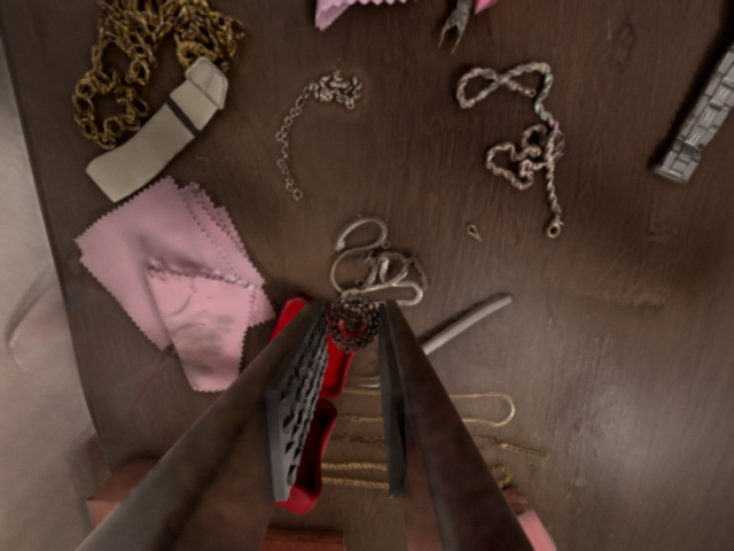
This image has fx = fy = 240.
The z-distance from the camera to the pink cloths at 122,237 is 5.8in.
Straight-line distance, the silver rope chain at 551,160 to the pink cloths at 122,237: 10.0in.
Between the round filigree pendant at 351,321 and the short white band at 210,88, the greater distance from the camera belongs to the short white band.
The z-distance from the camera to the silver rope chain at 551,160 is 5.4in.
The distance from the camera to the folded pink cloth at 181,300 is 5.8in.
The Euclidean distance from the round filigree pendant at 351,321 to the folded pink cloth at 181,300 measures 4.8in.
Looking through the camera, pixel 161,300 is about 5.7in away.
